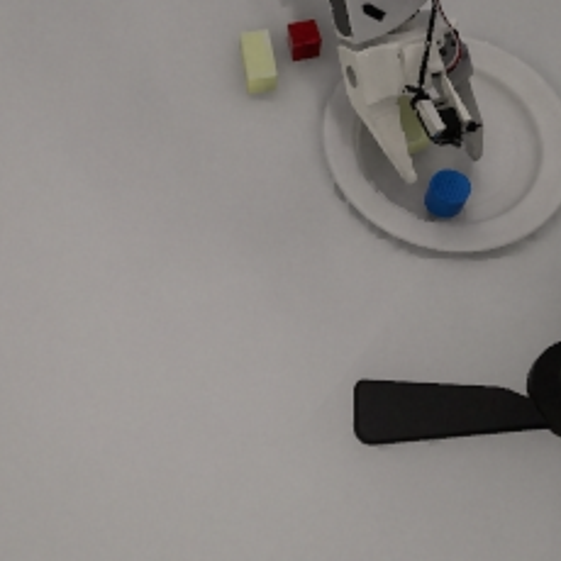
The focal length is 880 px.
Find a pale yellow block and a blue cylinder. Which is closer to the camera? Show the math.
Pale yellow block: pixel (262, 50), depth: about 61.4 cm
Blue cylinder: pixel (445, 201), depth: about 55.6 cm
Comparison: 55.6 < 61.4
Closer: blue cylinder
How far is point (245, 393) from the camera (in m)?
0.526
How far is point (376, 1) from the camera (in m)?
0.488
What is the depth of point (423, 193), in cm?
58.4
